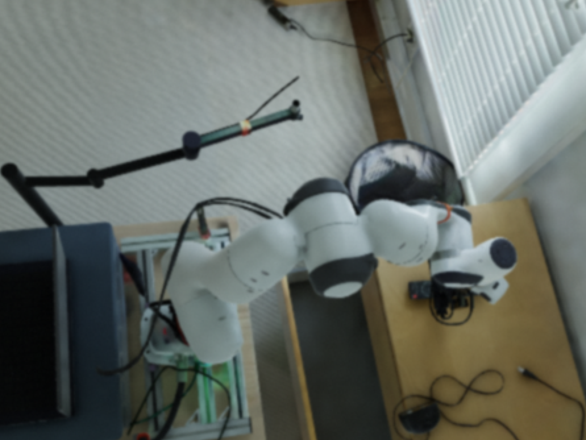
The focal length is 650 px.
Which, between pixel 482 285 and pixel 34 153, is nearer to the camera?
pixel 482 285

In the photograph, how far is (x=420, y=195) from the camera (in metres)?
2.16

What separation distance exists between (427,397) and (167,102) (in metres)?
1.61

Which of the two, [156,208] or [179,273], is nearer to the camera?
[179,273]

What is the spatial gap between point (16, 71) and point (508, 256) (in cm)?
209.9

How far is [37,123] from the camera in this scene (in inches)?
101.06

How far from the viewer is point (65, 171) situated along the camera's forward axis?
8.257 feet

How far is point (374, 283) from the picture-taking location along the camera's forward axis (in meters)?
1.76

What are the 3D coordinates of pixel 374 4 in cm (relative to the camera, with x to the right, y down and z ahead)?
(35.9, -94.2, 285.0)

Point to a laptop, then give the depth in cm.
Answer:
(1,369), 140.7 cm

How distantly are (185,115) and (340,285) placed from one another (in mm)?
1715

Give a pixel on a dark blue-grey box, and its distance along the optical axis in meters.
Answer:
[108,324], 1.482 meters

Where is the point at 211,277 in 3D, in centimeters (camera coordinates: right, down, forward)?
(-14.8, 10.5, 119.3)

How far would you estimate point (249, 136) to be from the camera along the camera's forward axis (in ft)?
8.63

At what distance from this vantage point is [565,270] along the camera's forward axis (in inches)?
67.67

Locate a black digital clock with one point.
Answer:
(412, 422)

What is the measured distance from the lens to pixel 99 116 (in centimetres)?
259.9

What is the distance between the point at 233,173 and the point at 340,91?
580mm

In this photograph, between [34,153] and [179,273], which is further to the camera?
[34,153]

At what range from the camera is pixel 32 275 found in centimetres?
147.6
